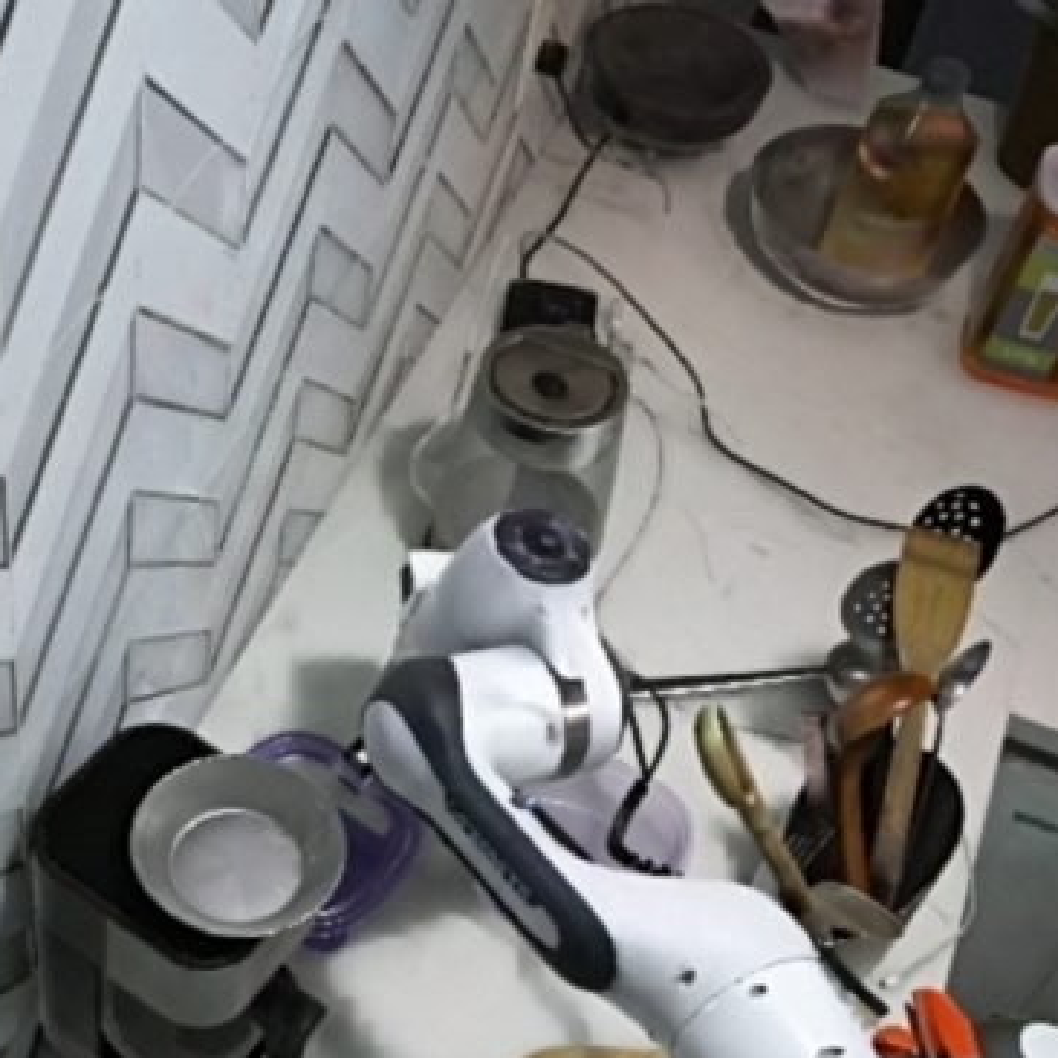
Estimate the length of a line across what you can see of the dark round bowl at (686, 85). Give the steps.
Real size ≈ 20.1 cm
Endpoints: (586, 85), (771, 85)
Size in the image = 771 - 586 = 185 px
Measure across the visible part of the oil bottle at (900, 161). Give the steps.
Real size ≈ 11.2 cm
Endpoints: (858, 145), (962, 186)
Size in the image = √((962 - 858)² + (186 - 145)²) = 112 px
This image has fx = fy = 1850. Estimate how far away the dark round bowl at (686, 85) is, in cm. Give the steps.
Distance = focal length · real size / size in the image = 1850 · 20.1 / 185 = 201.0 cm
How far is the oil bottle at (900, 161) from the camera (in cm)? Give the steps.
Distance = focal length · real size / size in the image = 1850 · 11.2 / 112 = 185.0 cm
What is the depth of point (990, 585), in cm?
174.4
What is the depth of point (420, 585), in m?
1.356
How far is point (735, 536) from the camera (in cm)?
174.9
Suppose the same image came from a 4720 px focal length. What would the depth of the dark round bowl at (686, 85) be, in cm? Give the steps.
Distance = focal length · real size / size in the image = 4720 · 20.1 / 185 = 512.8 cm
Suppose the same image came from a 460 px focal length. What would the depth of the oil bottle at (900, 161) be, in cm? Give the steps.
Distance = focal length · real size / size in the image = 460 · 11.2 / 112 = 46.0 cm
